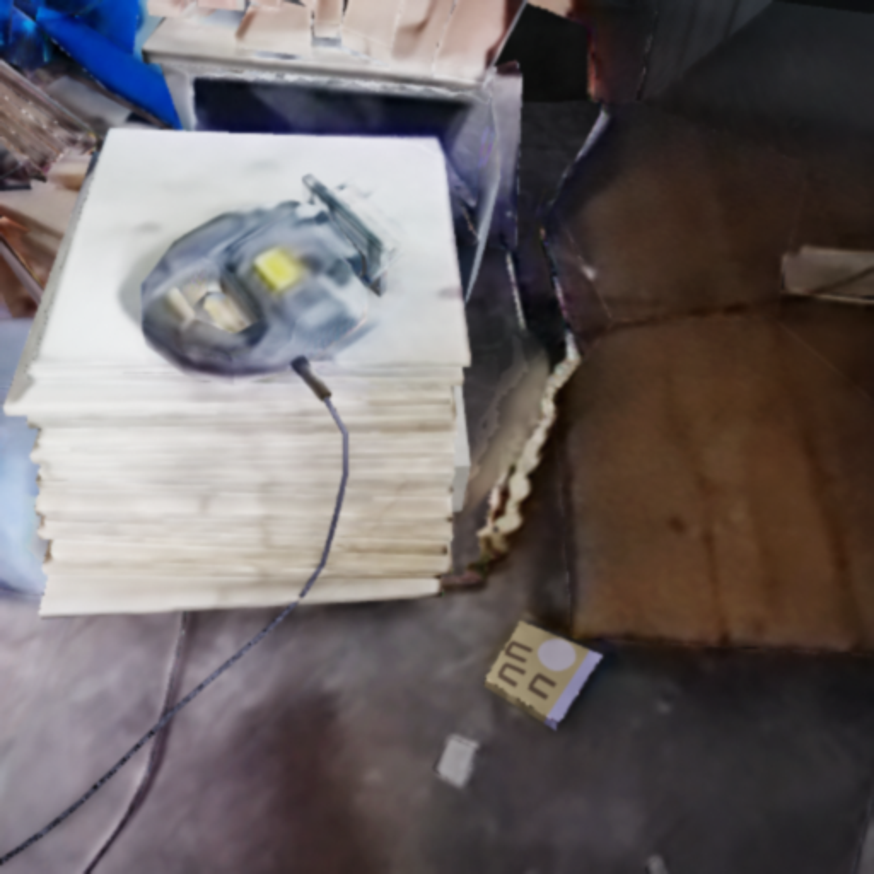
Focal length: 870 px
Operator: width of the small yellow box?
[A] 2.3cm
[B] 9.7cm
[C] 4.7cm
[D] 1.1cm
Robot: [B] 9.7cm
